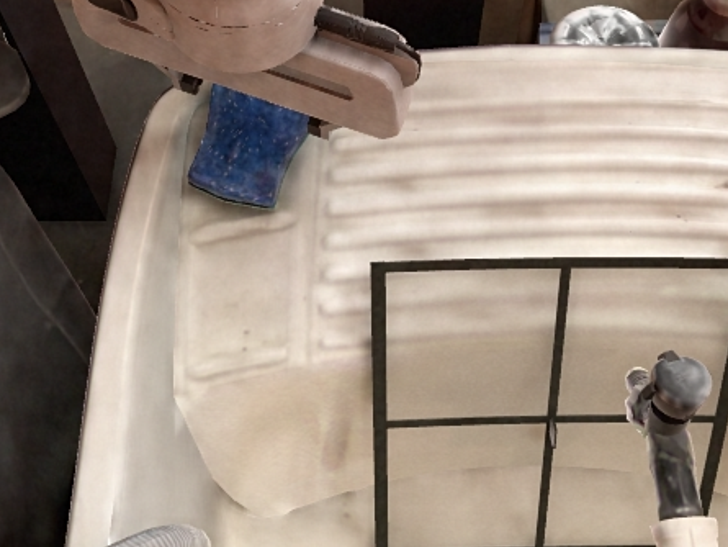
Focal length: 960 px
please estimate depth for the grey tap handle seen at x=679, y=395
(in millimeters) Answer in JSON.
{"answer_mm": 396}
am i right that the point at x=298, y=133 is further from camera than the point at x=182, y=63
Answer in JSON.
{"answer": true}
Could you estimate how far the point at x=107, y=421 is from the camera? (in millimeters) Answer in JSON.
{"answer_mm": 554}
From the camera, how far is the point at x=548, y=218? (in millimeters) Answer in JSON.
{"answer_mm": 672}
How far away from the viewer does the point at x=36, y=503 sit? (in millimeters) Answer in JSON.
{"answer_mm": 1149}
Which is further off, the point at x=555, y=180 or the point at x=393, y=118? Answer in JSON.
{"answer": "point at x=555, y=180"}
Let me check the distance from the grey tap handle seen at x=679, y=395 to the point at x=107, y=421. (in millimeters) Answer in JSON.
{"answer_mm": 318}
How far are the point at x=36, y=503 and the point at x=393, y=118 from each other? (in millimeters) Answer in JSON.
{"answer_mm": 798}
